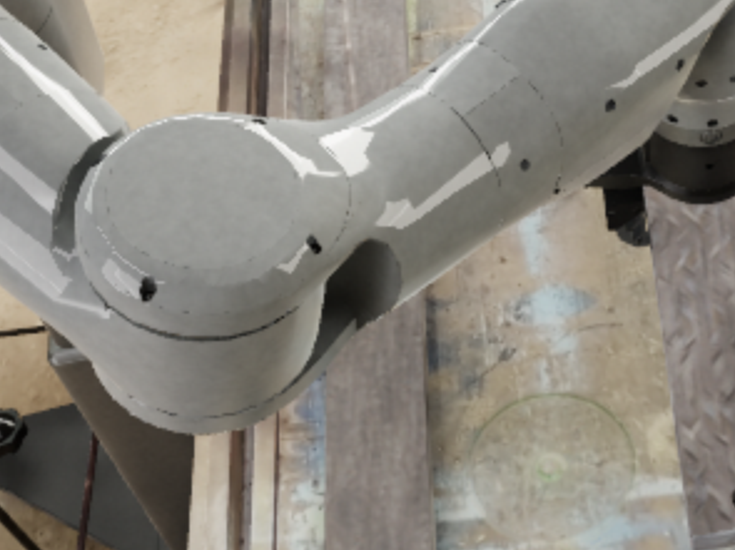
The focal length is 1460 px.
Estimate depth: pixel (x=708, y=284).
Options: 190.1 centimeters | 93.6 centimeters
Answer: 93.6 centimeters
Pixel (x=407, y=327) — depth?
Options: 106.3 centimeters | 56.6 centimeters | 30.2 centimeters
Answer: 106.3 centimeters
What's the depth to pixel (x=195, y=247)?
Options: 250.4 centimeters | 151.6 centimeters | 55.6 centimeters | 91.8 centimeters
Answer: 55.6 centimeters
What depth does the camera see pixel (x=145, y=43) at?
Options: 242.7 centimeters | 486.5 centimeters | 975.3 centimeters
Answer: 242.7 centimeters
Out of pixel (x=392, y=342) and pixel (x=733, y=404), which is closer in?
Options: pixel (x=392, y=342) | pixel (x=733, y=404)
Answer: pixel (x=733, y=404)
Tell me the distance from the viewpoint to pixel (x=534, y=105).
Options: 322.0 centimeters | 187.8 centimeters | 63.8 centimeters | 109.5 centimeters
Answer: 63.8 centimeters
Measure how far pixel (x=145, y=43) and pixel (x=407, y=327) are from each other.
Options: 322.8 centimeters | 147.9 centimeters
Answer: 147.9 centimeters
what is distance between pixel (x=392, y=342) and pixel (x=195, y=247)
Options: 13.2 centimeters | 51.2 centimeters | 6.7 centimeters | 26.0 centimeters
Answer: 51.2 centimeters
